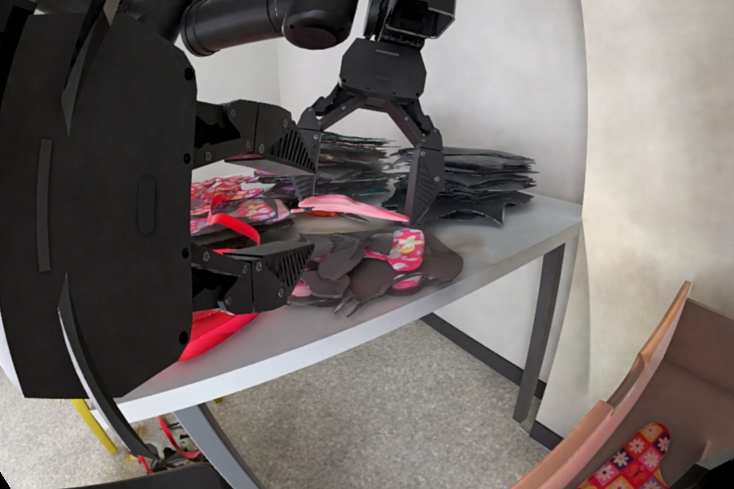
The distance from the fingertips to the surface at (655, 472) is 444 mm.
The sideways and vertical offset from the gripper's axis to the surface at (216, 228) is 291 mm to the left and 27 mm down.
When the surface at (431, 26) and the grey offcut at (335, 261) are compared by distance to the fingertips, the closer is the surface at (431, 26).
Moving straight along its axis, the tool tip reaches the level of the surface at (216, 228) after 278 mm.
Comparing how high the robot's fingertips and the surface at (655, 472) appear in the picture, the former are higher.
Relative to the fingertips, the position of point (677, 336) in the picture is lower.
